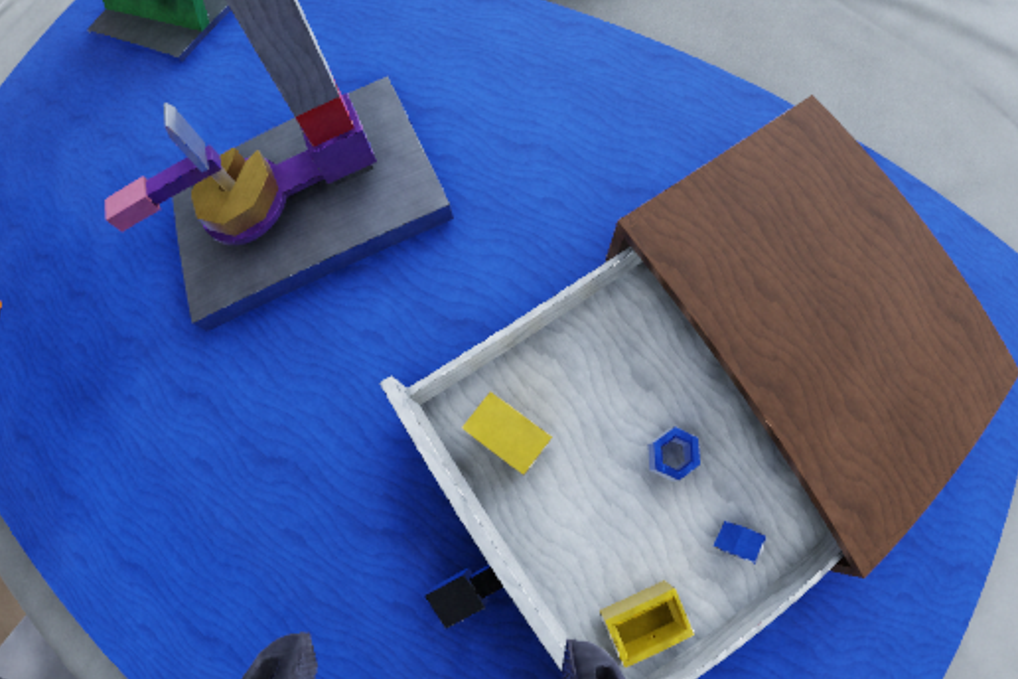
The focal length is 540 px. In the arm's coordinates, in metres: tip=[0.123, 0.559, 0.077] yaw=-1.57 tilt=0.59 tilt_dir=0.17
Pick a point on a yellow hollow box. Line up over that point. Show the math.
Yellow hollow box: pixel (636, 642)
Spot straight below the gripper: (484, 571)
Gap right in the picture ≈ 0.063 m
Gap up in the picture ≈ -0.037 m
Picture right, in the arm's axes = (cos(yaw), sin(yaw)) = (cos(-1.57), sin(-1.57)) = (0.001, -1.000)
Picture up, in the arm's axes = (-sin(yaw), cos(yaw)) = (1.000, 0.001)
Move = gap right × picture right + gap up × picture up = 0.063 × (0.001, -1.000) + (-0.037) × (1.000, 0.001) = (-0.037, -0.063) m
New position = tip + move = (0.123, 0.559) + (-0.037, -0.063) = (0.086, 0.496) m
Distance to move = √((-0.037)² + (-0.063)²) = 0.073 m
Already lined up (within 0.02 m)? 0.073 ≥ 0.02, so no
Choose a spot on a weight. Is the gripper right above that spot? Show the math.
Weight: pixel (208, 208)
Spot straight below the gripper: (484, 571)
Gap right in the picture ≈ -0.138 m
Gap up in the picture ≈ 0.163 m
Picture right, in the arm's axes = (cos(yaw), sin(yaw)) = (cos(-1.57), sin(-1.57)) = (0.001, -1.000)
Picture up, in the arm's axes = (-sin(yaw), cos(yaw)) = (1.000, 0.001)
Move = gap right × picture right + gap up × picture up = -0.138 × (0.001, -1.000) + 0.163 × (1.000, 0.001) = (0.163, 0.138) m
New position = tip + move = (0.123, 0.559) + (0.163, 0.138) = (0.286, 0.697) m
Distance to move = √(0.163² + 0.138²) = 0.214 m
Lined up (within 0.02 m)? 0.214 ≥ 0.02, so no
